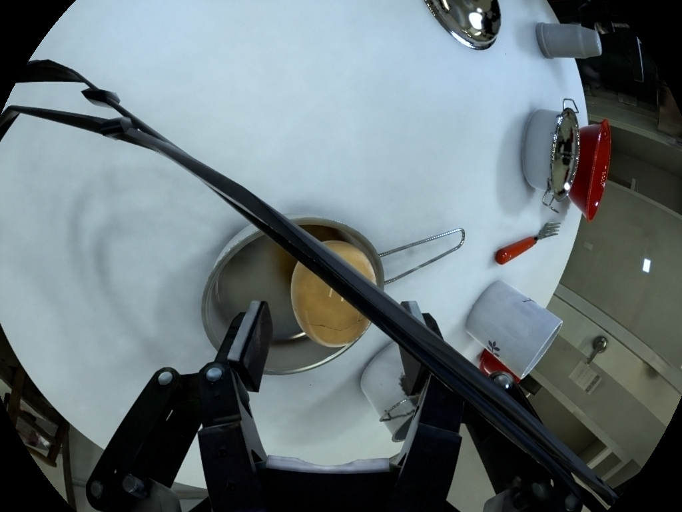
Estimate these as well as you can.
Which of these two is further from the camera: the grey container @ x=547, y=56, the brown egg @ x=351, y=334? The grey container
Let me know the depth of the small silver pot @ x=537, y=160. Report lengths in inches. 7.0 inches
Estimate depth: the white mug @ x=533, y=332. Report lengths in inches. 7.8 inches
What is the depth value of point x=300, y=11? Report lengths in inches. 3.2 inches
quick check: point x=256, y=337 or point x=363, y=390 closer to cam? Point x=256, y=337
